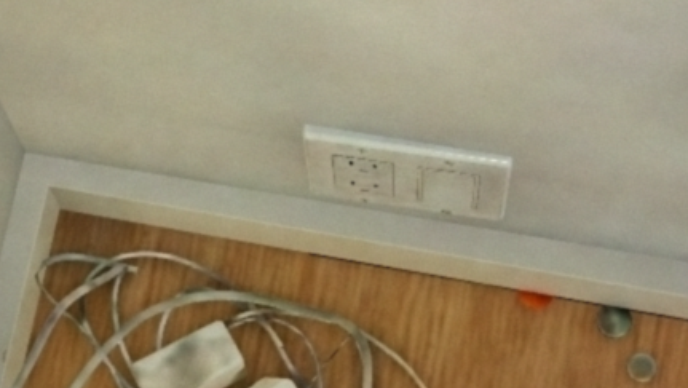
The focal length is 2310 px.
Query: depth from camera for the white wall plate at (x=332, y=166)
[A] 1.24 metres
[B] 0.67 metres
[C] 2.29 metres
Result: A
Query: I'm wondering how far the white wall plate at (x=332, y=166) is from the light switch rocker at (x=452, y=195).
[A] 0.07 metres
[B] 0.02 metres
[C] 0.01 metres
[D] 0.03 metres
Result: A
Query: What's the distance to pixel (x=307, y=35) from the camera position?
[A] 0.53 metres
[B] 0.27 metres
[C] 1.07 metres
[D] 0.13 metres
Result: C
Query: I want to know how far the light switch rocker at (x=452, y=195) is from the camera.
[A] 1.26 metres
[B] 0.69 metres
Result: A
Query: Is the distance from the camera to pixel (x=490, y=58) greater than the distance to the white charger at (x=216, y=366)?
[A] No
[B] Yes
Result: A
Query: Distance of pixel (x=130, y=288) from camera < 2.5 metres?
[A] Yes
[B] No
Result: A
